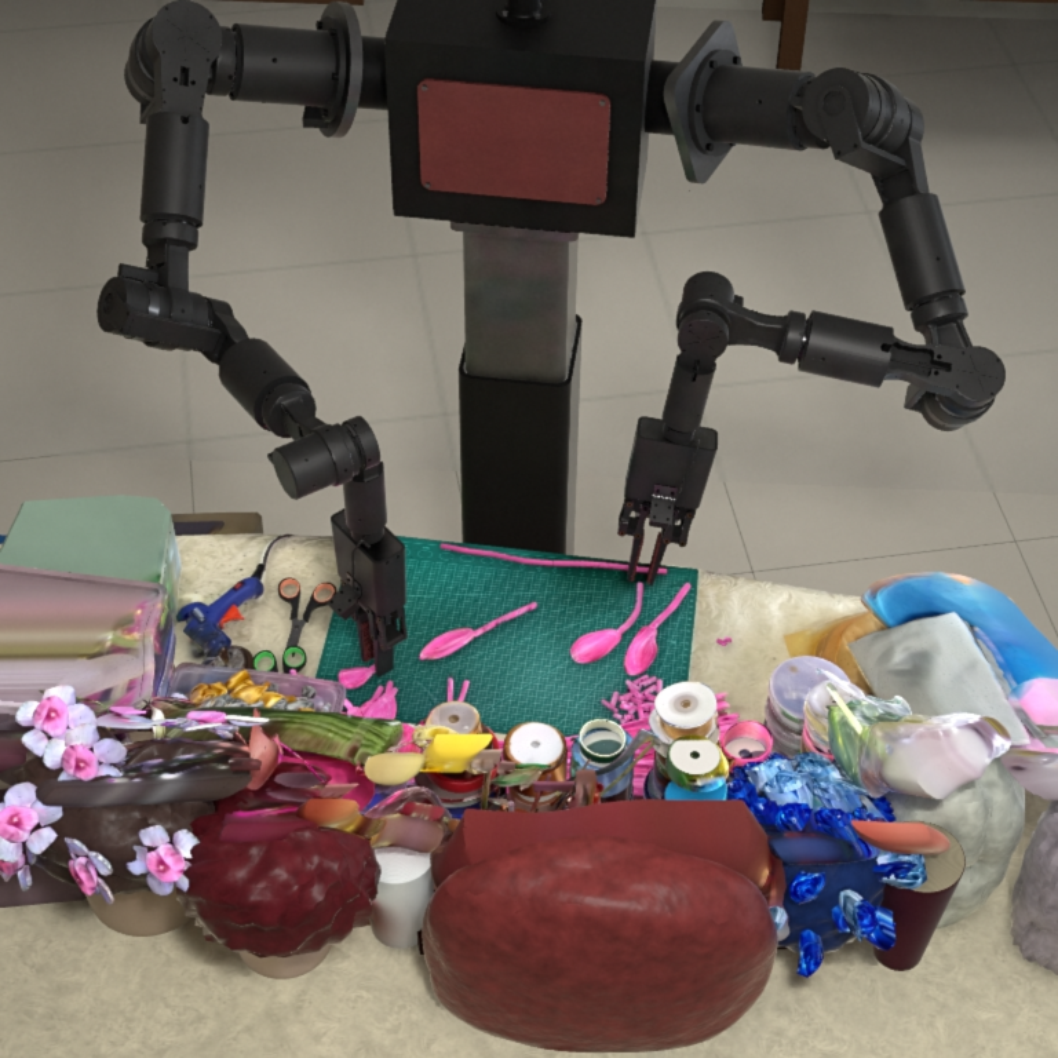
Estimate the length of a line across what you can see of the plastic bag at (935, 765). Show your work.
Real size ≈ 14.4 cm
Edges: (886, 796), (1002, 725)
Size in the image = √((1002 − 886)² + (796 − 725)²) = 136 px
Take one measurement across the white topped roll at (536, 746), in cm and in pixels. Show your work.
Real size ≈ 6.8 cm
Edges: (507, 735), (563, 757)
Size in the image = √((563 − 507)² + (757 − 735)²) = 60 px
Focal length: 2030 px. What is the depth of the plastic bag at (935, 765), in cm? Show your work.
Distance from the camera = focal length × real size ÷ size in the image = 2030 × 14.4 ÷ 136 = 214.9 cm
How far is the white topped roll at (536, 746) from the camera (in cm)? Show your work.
Distance from the camera = focal length × real size ÷ size in the image = 2030 × 6.8 ÷ 60 = 230.1 cm
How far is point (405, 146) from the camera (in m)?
2.53
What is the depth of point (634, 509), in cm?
245.2
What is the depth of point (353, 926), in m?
2.08
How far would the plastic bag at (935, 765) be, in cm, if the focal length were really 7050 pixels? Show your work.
Distance from the camera = focal length × real size ÷ size in the image = 7050 × 14.4 ÷ 136 = 746.5 cm
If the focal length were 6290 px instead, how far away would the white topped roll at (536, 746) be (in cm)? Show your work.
Distance from the camera = focal length × real size ÷ size in the image = 6290 × 6.8 ÷ 60 = 712.9 cm
